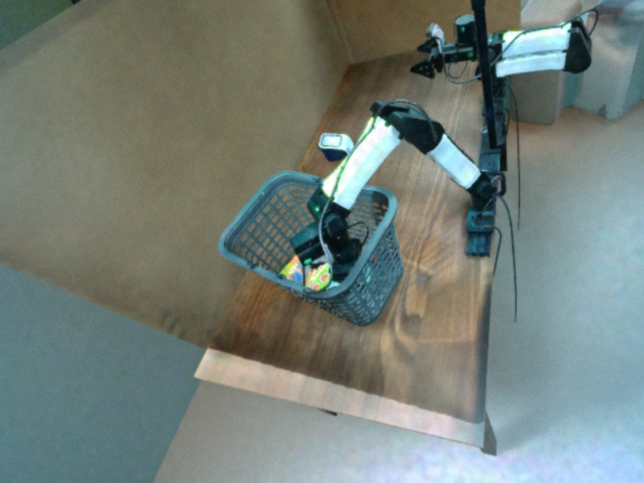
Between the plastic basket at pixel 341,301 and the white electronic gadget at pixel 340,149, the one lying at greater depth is the white electronic gadget.
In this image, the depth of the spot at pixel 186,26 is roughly forty inches.
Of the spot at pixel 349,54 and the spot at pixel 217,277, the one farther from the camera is the spot at pixel 349,54.
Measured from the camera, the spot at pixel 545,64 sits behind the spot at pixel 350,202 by twelve inches.
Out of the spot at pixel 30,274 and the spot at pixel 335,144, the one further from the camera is the spot at pixel 335,144.
